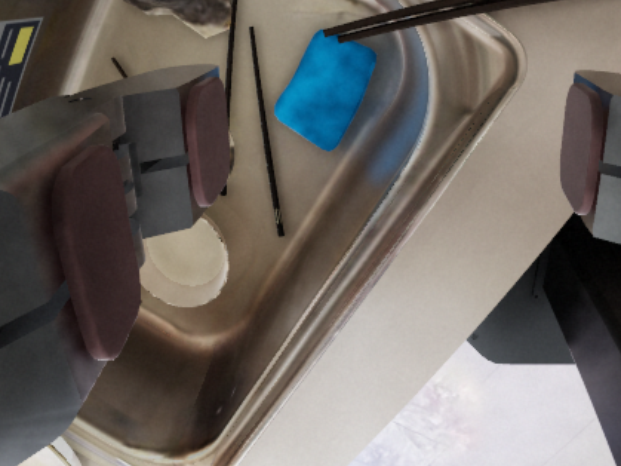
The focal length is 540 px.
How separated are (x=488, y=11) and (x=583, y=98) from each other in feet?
0.724

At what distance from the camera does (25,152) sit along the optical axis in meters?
0.064

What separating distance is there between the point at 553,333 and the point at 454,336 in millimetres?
743

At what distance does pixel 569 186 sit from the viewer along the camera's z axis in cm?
12.4

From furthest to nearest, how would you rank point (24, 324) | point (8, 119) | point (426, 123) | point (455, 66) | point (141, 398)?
point (141, 398) > point (426, 123) > point (455, 66) > point (8, 119) > point (24, 324)

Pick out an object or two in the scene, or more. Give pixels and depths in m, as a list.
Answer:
- blue sponge (323, 115): 0.535 m

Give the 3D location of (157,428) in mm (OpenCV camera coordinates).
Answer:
(-177, 218, 574)

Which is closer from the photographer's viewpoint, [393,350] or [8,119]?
[8,119]

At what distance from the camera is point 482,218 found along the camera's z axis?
366mm

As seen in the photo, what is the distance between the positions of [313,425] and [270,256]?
0.740 ft

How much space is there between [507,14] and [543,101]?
0.206 ft

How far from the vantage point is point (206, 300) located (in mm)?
608

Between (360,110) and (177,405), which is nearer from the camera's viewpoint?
(360,110)

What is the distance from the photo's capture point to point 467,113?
0.337 metres

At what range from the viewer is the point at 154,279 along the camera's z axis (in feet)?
2.058

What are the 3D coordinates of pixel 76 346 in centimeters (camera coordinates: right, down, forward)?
(-3.2, 1.5, 6.9)

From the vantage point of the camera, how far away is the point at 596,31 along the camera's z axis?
29.9cm

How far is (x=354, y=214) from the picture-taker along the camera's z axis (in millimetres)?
439
